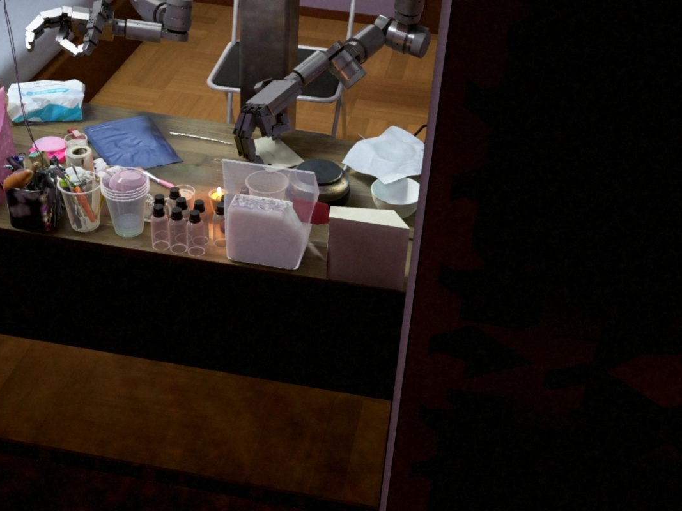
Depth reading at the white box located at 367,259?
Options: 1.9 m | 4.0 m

1.9 m

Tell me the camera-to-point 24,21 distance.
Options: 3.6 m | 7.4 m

3.6 m

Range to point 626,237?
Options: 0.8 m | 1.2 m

1.2 m

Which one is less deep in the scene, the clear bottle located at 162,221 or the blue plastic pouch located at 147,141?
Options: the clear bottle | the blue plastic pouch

the clear bottle

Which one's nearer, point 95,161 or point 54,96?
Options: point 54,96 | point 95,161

point 95,161

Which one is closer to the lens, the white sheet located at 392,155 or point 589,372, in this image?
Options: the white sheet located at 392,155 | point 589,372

point 589,372

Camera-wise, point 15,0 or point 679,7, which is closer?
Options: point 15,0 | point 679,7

point 679,7

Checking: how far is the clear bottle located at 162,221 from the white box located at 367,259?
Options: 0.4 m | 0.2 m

0.4 m

